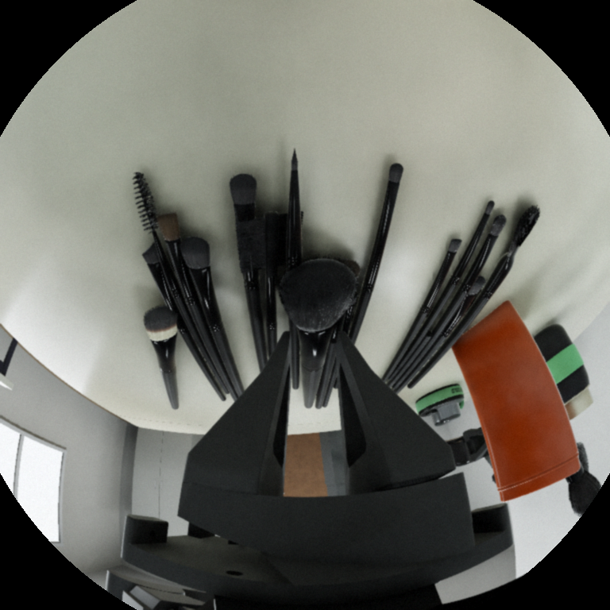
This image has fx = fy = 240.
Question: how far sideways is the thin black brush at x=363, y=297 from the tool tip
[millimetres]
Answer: right 24 mm

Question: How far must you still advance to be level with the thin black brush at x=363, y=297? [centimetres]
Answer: about 1.2 cm

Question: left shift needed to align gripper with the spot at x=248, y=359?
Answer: yes

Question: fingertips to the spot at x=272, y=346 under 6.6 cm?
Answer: yes

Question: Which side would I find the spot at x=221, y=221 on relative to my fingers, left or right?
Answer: left

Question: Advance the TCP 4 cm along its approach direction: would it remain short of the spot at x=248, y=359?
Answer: no

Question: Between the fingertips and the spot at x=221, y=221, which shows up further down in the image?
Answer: the fingertips

